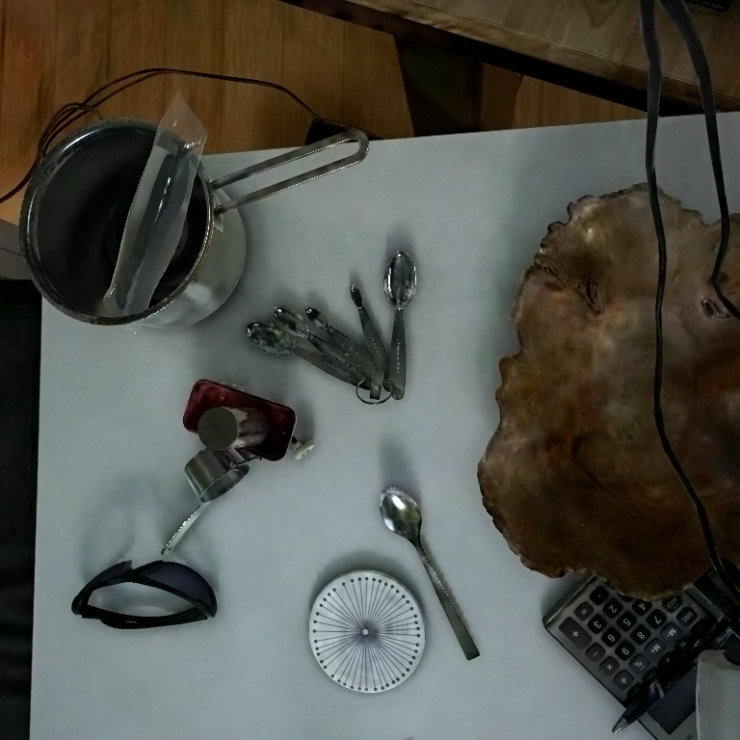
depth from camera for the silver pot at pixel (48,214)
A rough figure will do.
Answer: Around 22 in
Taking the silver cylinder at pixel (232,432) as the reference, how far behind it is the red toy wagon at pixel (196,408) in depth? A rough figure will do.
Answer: Around 3 in
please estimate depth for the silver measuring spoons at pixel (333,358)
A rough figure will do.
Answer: Around 23 in
